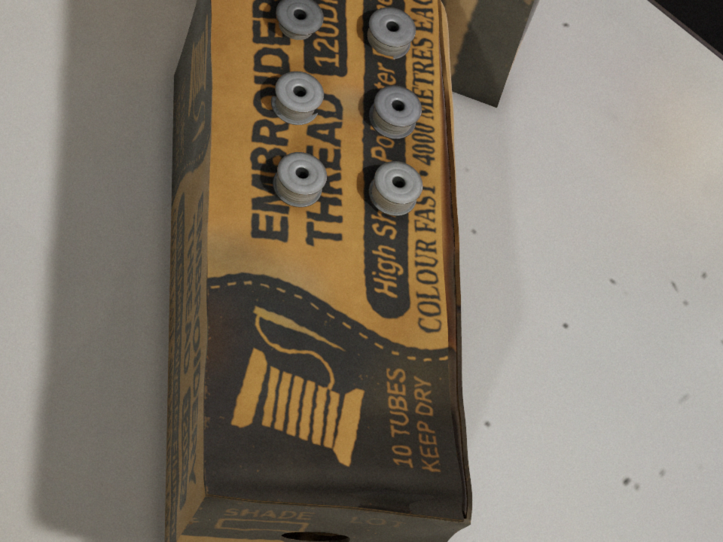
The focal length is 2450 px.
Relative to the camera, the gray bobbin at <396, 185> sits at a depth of 108 centimetres.
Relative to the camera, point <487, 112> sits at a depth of 124 centimetres.
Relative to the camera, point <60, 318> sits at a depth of 113 centimetres.
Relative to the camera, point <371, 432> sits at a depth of 102 centimetres.
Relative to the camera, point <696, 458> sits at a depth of 116 centimetres.
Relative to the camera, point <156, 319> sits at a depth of 114 centimetres.
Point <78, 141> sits 118 centimetres from the camera.
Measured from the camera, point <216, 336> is 102 centimetres away.
